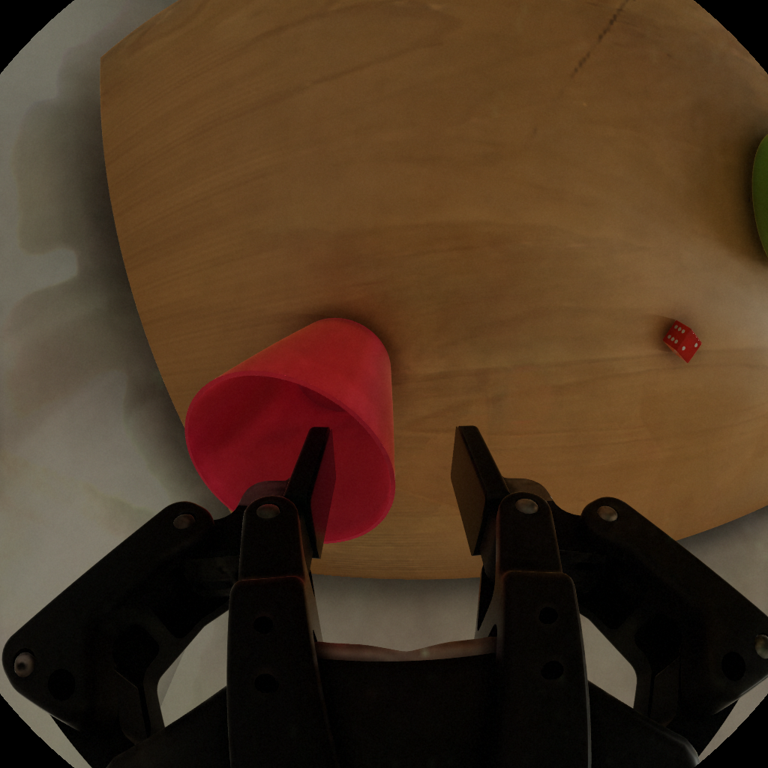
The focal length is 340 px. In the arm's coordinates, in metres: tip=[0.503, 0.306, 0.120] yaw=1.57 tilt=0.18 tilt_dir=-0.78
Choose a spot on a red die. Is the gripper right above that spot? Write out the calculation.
Red die: pixel (682, 333)
Spot straight below the gripper: (408, 360)
Offset right in the image ≈ 0.152 m
Offset up in the image ≈ 0.033 m
Image right, in the arm's axes = (cos(yaw), sin(yaw)) = (cos(1.57), sin(1.57)) = (0.001, 1.000)
Image up, in the arm's axes = (-sin(yaw), cos(yaw)) = (-1.000, 0.001)
Move = offset right · image right + offset up · image up = 0.152 · (0.001, 1.000) + 0.033 · (-1.000, 0.001) = (-0.033, 0.152) m
New position = tip + move = (0.503, 0.306) + (-0.033, 0.152) = (0.470, 0.458) m
Length of the move = √((-0.033)² + 0.152²) = 0.156 m
Lined up (within 0.02 m)? 0.156 ≥ 0.02, so no
